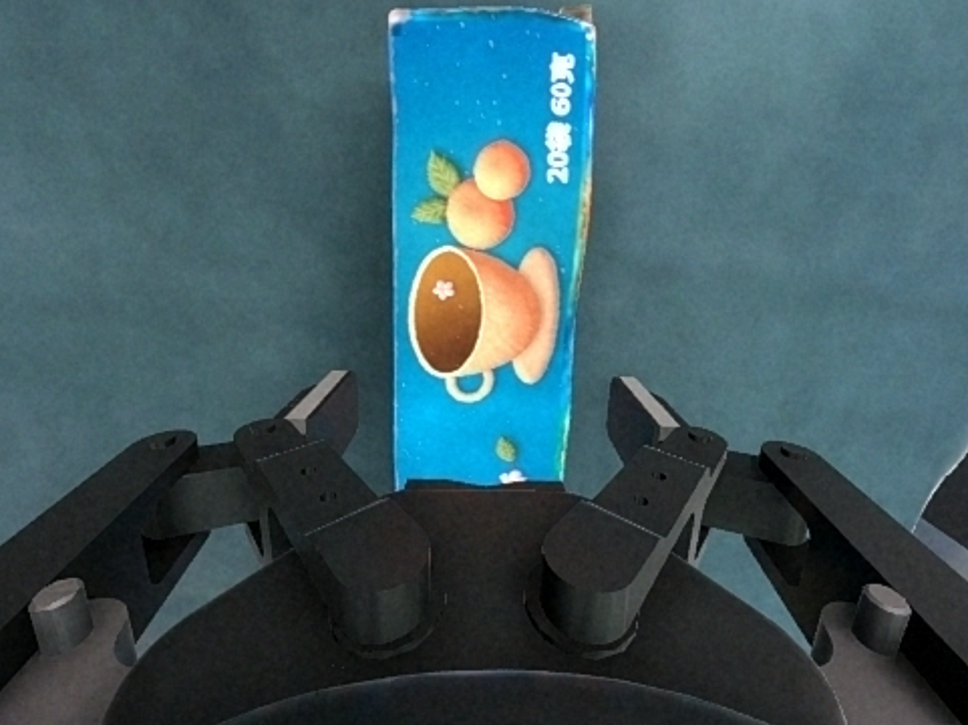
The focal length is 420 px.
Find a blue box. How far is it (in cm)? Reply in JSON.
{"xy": [498, 87], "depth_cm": 10.4}
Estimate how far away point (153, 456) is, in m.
0.085
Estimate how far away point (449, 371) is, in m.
0.123
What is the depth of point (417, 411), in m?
0.124
